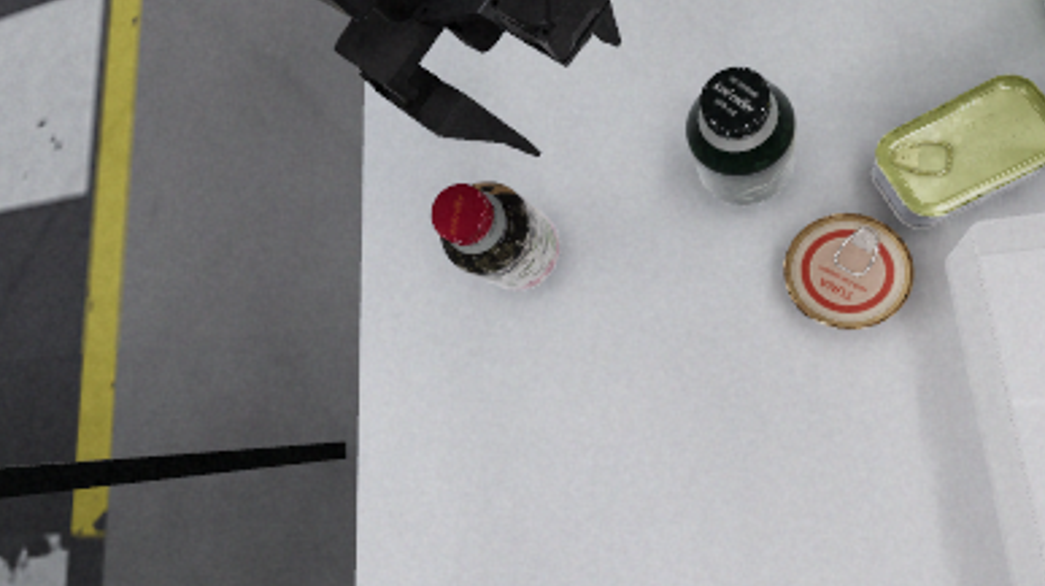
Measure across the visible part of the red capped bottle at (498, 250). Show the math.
Real size ≈ 6.1 cm
Endpoints: (483, 279), (526, 201)
Size in the image = √((526 - 483)² + (279 - 201)²) = 89 px
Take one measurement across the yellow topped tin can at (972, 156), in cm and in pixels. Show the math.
Real size ≈ 6.6 cm
Endpoints: (944, 102), (993, 196)
Size in the image = √((993 - 944)² + (196 - 102)²) = 106 px
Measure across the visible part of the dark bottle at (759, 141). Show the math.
Real size ≈ 6.2 cm
Endpoints: (694, 160), (796, 131)
Size in the image = √((796 - 694)² + (160 - 131)²) = 106 px
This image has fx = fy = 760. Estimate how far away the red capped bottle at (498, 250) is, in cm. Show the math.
Distance = focal length · real size / size in the image = 760 · 6.1 / 89 = 52.1 cm
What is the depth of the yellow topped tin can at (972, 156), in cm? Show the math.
Distance = focal length · real size / size in the image = 760 · 6.6 / 106 = 47.3 cm
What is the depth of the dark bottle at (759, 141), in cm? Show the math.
Distance = focal length · real size / size in the image = 760 · 6.2 / 106 = 44.5 cm
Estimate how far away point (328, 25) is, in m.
1.700
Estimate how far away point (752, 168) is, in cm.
46.1
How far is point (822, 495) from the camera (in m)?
0.492
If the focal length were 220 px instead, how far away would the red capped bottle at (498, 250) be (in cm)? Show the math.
Distance = focal length · real size / size in the image = 220 · 6.1 / 89 = 15.1 cm
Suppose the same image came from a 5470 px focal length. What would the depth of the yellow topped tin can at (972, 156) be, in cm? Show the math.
Distance = focal length · real size / size in the image = 5470 · 6.6 / 106 = 340.6 cm
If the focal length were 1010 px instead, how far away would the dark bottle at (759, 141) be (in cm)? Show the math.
Distance = focal length · real size / size in the image = 1010 · 6.2 / 106 = 59.1 cm
